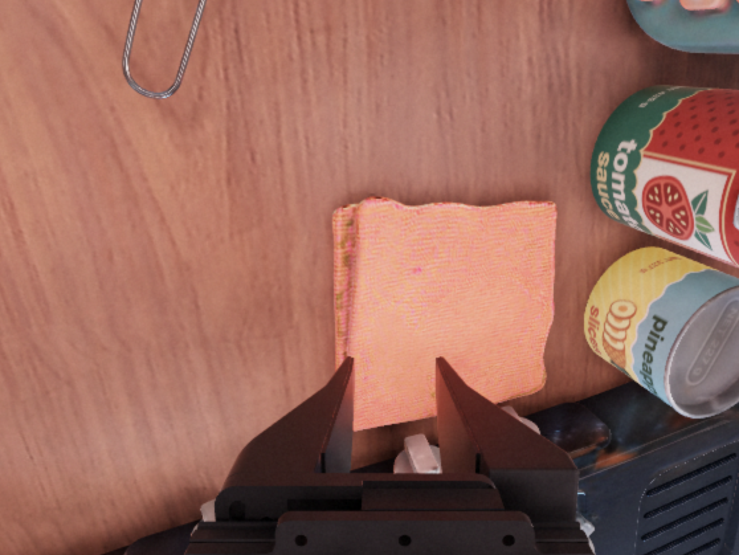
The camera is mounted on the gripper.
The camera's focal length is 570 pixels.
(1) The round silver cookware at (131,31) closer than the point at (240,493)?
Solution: no
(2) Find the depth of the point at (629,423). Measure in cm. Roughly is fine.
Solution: approximately 29 cm
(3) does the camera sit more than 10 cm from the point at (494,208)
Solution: yes
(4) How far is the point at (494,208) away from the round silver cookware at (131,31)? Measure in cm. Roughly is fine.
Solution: approximately 15 cm
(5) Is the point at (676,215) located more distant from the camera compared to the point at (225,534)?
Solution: yes
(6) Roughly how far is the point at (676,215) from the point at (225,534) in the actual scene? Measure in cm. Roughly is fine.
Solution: approximately 19 cm
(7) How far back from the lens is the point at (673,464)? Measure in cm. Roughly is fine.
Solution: approximately 28 cm
